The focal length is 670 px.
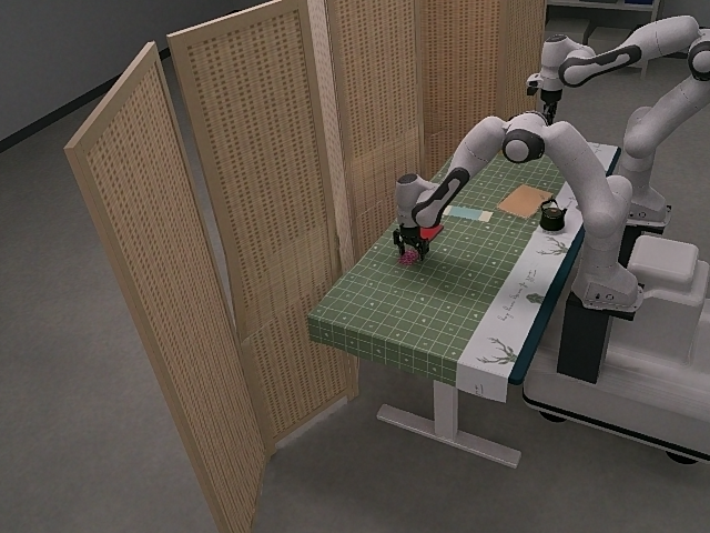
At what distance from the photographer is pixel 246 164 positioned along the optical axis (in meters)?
2.01

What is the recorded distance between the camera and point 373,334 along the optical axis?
7.111ft

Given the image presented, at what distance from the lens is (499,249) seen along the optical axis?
2456mm

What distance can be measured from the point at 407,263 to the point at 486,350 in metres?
0.50

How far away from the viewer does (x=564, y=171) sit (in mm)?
1963

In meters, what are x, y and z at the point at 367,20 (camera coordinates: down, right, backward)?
(-0.901, 0.047, -2.455)

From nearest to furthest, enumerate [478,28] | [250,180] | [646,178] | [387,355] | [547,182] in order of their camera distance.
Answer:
[250,180] < [387,355] < [646,178] < [547,182] < [478,28]

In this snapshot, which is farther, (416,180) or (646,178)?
(646,178)

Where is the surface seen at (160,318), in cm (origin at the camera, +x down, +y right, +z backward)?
(12.6, -47.6, -163.7)

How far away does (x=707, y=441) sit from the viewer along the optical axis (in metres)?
2.31

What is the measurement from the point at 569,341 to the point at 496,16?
5.228 feet

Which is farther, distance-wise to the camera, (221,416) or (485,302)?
(485,302)

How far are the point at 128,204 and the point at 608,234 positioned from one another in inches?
51.84

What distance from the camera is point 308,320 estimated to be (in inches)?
89.46

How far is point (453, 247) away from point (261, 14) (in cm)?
110.2

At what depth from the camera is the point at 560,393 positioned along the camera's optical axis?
2505 millimetres

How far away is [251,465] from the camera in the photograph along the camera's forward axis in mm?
2431
